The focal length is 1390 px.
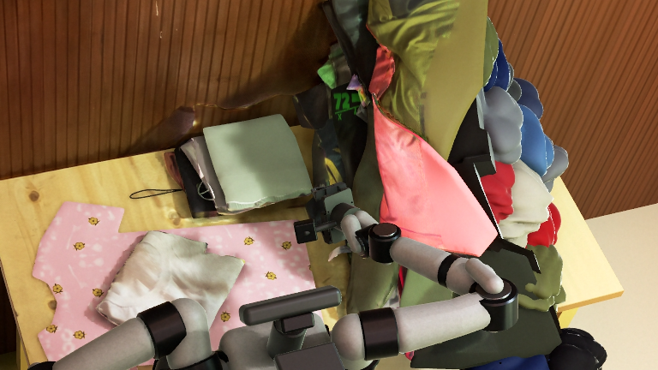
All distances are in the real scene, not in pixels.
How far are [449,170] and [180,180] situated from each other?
0.645 meters

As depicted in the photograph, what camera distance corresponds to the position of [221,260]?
2.986 m

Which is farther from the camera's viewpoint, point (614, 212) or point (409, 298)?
point (614, 212)

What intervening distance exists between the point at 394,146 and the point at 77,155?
73.7 cm

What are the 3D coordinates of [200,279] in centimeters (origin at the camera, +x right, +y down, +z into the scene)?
(-27.1, 20.0, 294.0)

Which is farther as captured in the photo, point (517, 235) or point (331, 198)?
point (517, 235)

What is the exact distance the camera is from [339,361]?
7.720 feet

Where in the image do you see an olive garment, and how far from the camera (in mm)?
(441, 99), 2895 mm

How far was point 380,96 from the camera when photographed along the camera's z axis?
114.43 inches

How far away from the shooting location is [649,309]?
409.3 cm

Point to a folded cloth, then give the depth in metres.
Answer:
(260,164), 3.094 metres

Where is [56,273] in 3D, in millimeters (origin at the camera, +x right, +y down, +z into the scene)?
(-574, 187, 2930)

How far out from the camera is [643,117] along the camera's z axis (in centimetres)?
390.3

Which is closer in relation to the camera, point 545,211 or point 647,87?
point 545,211

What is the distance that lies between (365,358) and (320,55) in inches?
36.97

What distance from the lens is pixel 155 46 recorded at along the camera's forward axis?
9.577 ft

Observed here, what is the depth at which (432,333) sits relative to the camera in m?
2.429

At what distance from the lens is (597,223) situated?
4.260 meters

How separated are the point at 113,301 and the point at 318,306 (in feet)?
2.136
